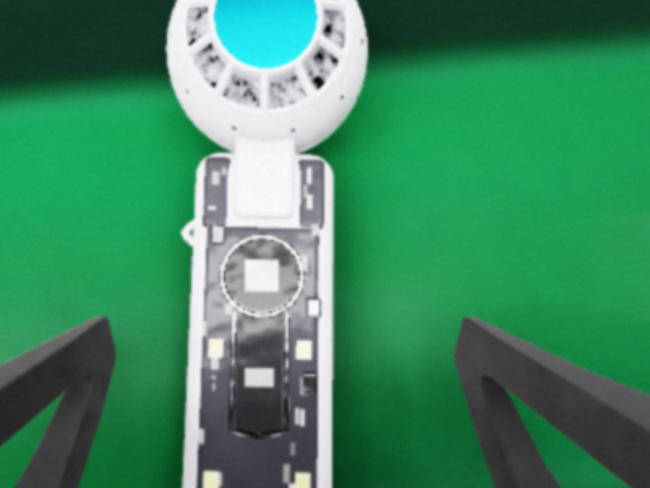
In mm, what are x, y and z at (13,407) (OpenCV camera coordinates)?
(-53, 28, 67)

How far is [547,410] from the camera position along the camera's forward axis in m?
0.08

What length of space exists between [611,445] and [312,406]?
7.4 centimetres

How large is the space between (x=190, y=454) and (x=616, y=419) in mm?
103

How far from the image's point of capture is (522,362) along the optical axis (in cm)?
9.0

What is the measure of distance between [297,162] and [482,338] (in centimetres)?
7.1

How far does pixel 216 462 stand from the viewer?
120 mm

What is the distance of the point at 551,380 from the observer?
0.08m

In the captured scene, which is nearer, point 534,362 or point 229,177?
point 534,362

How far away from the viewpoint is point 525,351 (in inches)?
3.60

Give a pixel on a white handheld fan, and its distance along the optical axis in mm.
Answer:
(266,17), 111 mm

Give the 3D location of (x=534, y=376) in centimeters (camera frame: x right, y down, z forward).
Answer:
(3.8, 2.5, 8.7)

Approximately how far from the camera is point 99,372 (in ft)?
0.33

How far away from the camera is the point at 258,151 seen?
12.8cm

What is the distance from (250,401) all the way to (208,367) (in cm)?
1.6

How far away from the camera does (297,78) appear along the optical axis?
4.69 inches
